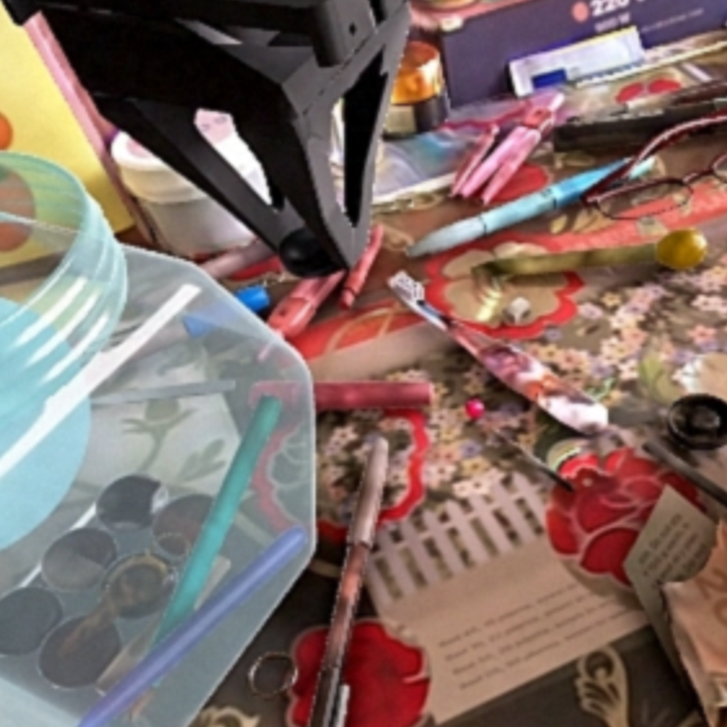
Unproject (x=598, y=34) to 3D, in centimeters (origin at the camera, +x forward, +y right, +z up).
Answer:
(51.8, 14.8, 19.2)

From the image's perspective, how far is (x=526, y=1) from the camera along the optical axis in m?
0.496

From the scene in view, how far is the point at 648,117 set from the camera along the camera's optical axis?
1.446 ft

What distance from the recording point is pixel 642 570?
243 mm

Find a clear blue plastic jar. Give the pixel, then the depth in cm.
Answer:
[27, 443], 17.9 cm

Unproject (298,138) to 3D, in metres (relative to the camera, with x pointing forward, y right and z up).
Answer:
(0.223, -0.014, 0.053)

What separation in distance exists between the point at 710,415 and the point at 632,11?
12.76 inches

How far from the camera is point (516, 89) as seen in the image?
0.511 m

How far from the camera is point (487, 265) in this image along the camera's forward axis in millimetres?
383

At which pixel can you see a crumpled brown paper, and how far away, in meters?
(705, 617), 0.222 meters

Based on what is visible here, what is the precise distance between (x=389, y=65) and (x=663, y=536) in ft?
0.553

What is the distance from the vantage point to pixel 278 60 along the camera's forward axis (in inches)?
8.58

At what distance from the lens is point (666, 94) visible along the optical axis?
0.468 metres

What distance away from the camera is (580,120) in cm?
46.6
